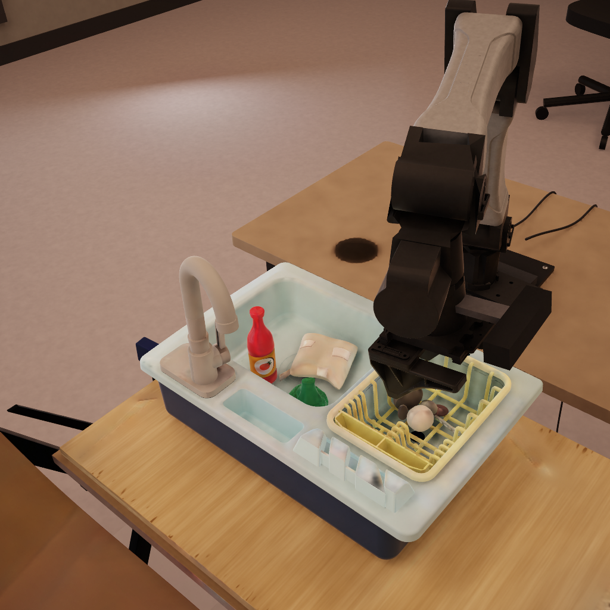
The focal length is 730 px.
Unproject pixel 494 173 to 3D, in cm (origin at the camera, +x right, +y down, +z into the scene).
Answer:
(23.4, -16.3, 90.4)

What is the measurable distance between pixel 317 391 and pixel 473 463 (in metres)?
0.213

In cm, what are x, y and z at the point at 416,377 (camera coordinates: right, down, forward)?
(11.3, 7.4, 74.4)

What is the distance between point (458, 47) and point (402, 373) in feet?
1.068

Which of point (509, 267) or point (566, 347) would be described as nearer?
point (566, 347)

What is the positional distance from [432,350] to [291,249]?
566 mm

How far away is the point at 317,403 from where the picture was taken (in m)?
0.842

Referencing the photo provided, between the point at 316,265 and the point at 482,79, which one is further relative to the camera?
the point at 316,265

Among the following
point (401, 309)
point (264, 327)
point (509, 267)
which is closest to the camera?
point (401, 309)

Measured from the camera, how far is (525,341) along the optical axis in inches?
25.95

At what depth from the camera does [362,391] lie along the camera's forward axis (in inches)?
31.92

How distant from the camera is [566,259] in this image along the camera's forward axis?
3.899ft

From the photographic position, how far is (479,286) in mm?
1075

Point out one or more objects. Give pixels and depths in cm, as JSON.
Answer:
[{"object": "grey faucet", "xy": [177, 372], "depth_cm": 83.1}, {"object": "red sauce bottle", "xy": [267, 364], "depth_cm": 88.3}, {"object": "yellow dish rack", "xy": [357, 436], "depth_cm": 74.9}]

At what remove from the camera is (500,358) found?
64.5 centimetres

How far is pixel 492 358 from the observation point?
65.2 cm

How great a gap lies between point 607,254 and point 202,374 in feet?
2.427

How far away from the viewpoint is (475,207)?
0.621 meters
